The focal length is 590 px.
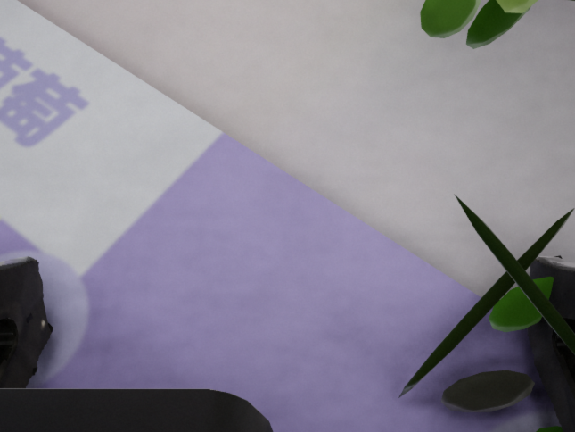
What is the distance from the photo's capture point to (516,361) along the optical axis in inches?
4.38

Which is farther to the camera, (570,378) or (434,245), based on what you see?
(434,245)

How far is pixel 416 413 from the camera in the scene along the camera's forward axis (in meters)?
0.107

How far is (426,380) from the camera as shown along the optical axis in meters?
0.110

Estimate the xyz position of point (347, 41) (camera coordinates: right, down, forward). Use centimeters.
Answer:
(1.6, -4.5, 15.6)

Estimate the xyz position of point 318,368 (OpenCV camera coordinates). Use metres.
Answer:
(0.006, 0.029, 0.111)

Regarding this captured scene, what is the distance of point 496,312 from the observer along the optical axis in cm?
10.3

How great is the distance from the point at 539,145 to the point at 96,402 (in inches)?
5.18

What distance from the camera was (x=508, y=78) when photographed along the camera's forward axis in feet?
0.490

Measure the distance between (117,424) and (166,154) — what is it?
11.0 cm

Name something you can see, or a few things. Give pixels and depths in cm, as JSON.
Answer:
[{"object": "green potted plant", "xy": [522, 300], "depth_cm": 10.1}]

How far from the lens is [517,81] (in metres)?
0.149

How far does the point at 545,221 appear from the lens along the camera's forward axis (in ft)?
0.427

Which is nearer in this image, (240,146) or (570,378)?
(570,378)

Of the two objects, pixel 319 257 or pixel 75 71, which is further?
pixel 75 71

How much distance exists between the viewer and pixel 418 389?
0.358ft

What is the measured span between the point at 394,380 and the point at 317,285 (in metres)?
0.024
